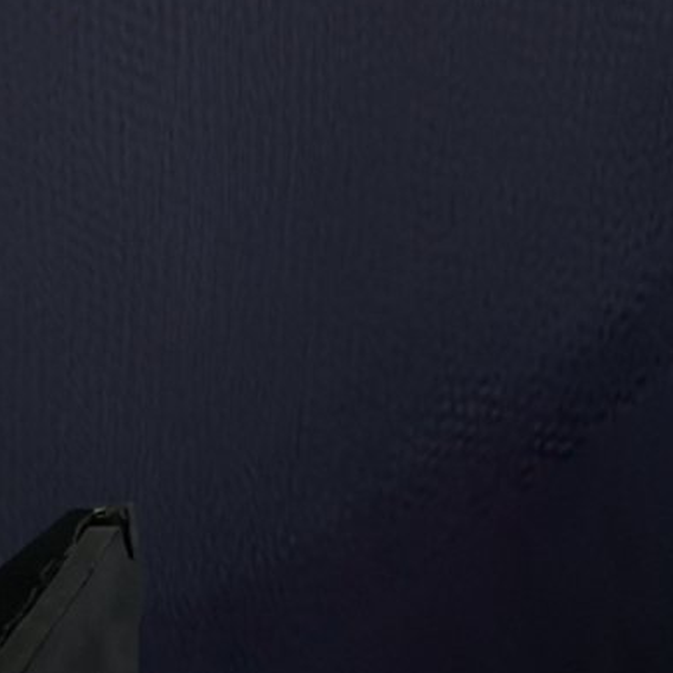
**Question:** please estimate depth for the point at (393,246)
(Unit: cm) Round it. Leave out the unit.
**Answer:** 20

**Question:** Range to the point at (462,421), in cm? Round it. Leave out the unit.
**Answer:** 20

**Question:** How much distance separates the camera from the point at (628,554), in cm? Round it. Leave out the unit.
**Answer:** 21

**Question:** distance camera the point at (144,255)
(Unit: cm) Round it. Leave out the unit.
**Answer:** 20

